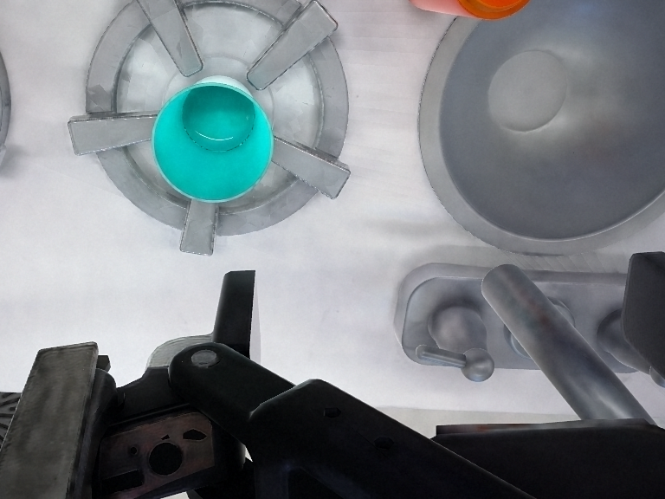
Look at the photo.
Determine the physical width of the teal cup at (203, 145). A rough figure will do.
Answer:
5 cm
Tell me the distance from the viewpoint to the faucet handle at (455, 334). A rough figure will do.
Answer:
35 cm
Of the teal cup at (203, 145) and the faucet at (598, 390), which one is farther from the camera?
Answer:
the teal cup
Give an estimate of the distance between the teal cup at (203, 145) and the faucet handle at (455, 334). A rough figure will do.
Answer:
16 cm
